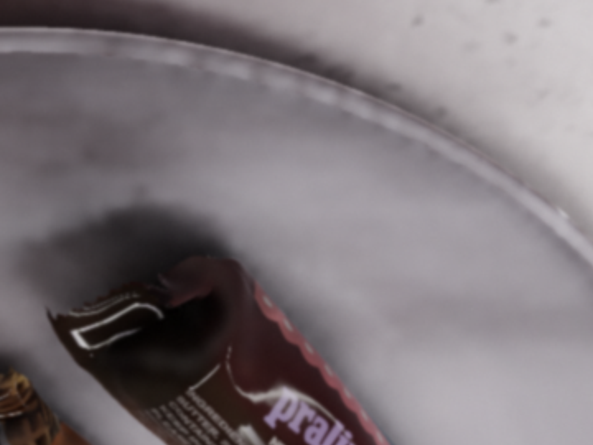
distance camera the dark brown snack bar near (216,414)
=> Looking through the camera, the dark brown snack bar near (216,414) is about 16.4 cm away.
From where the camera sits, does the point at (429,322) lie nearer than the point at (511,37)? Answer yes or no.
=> No
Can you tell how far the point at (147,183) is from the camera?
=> In camera coordinates, the point at (147,183) has a depth of 17.2 cm.
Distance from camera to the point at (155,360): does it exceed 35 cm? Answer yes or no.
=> No
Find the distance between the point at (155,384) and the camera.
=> From the lens, the point at (155,384) is about 16.3 cm away.
